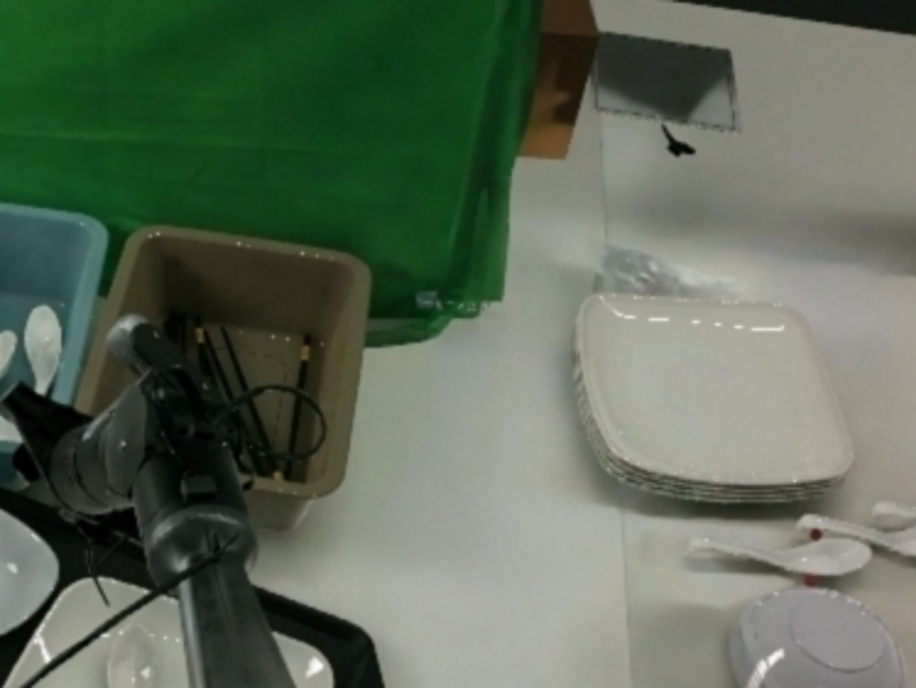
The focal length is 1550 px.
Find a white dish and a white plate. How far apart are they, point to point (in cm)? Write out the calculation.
White dish: at (799, 628), depth ≈ 122.1 cm
White plate: at (669, 361), depth ≈ 147.2 cm
Difference in the image plane ≈ 22.6 cm
Depth difference = 147.2 - 122.1 = 25.1 cm
Straight-line distance = √(difference in the image plane² + depth difference²) = √(22.6² + 25.1²) = 33.8 cm
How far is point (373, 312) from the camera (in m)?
1.521
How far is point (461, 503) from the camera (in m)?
1.369
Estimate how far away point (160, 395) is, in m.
0.779
